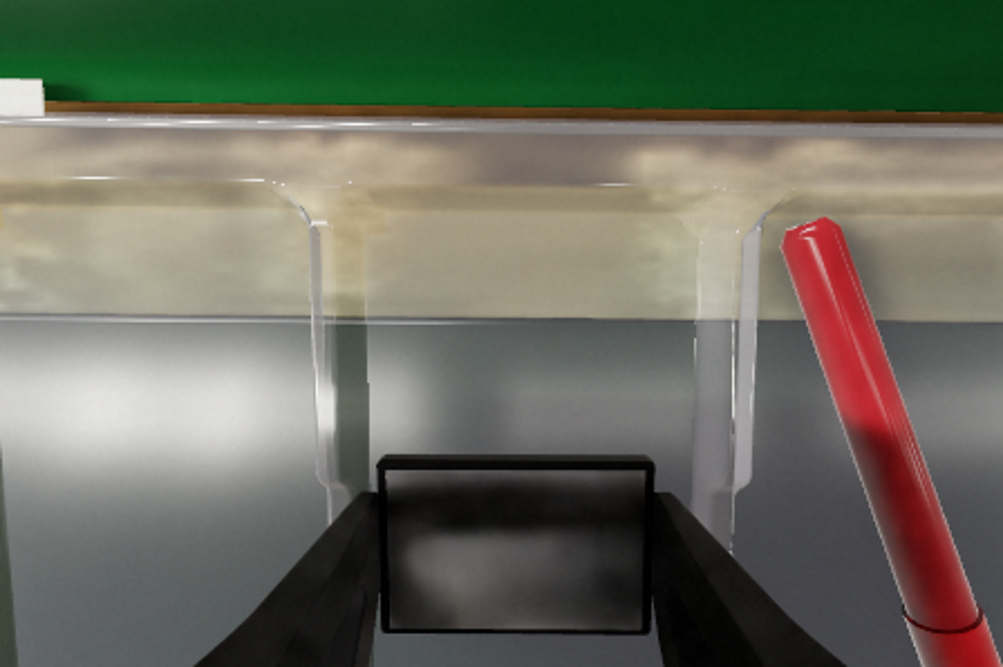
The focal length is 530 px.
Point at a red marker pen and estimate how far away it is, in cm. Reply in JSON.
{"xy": [907, 493], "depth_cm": 11.2}
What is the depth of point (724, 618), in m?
0.067
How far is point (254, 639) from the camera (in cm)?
6.1
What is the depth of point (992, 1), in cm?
12.4
